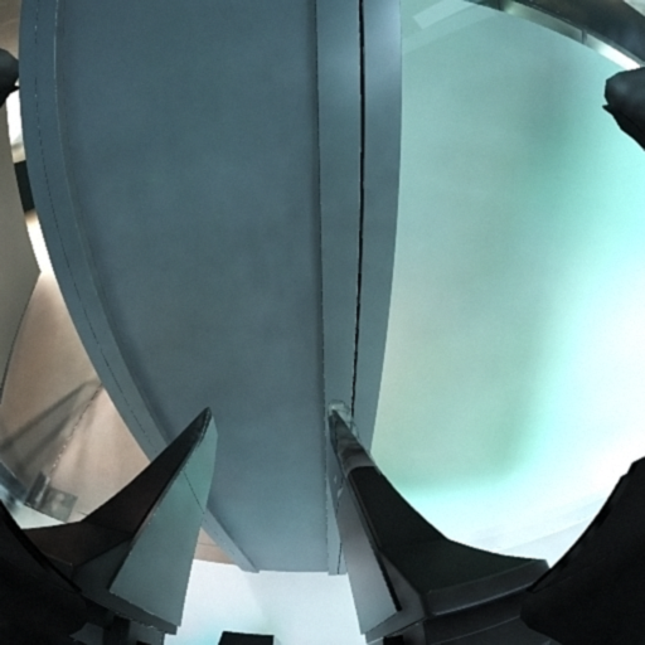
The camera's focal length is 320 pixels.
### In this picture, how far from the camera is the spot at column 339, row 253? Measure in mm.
231

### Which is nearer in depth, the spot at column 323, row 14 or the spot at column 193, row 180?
spot at column 323, row 14

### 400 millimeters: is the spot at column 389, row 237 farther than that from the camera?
nope

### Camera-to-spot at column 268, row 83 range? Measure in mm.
173

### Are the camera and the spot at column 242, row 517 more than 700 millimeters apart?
nope

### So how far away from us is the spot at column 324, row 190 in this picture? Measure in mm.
206

